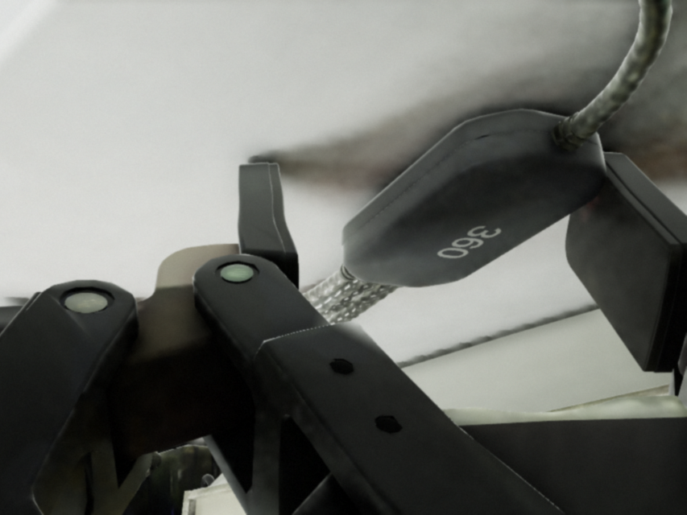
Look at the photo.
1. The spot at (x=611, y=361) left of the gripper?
No
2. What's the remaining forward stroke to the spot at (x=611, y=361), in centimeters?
About 1.0 cm
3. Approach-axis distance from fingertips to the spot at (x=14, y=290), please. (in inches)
About 1.3 in
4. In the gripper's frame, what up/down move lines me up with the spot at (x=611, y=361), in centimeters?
Down by 4.4 cm
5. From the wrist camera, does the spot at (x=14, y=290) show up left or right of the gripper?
Left
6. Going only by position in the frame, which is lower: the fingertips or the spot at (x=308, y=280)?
The spot at (x=308, y=280)
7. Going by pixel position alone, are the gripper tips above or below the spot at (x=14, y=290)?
Above
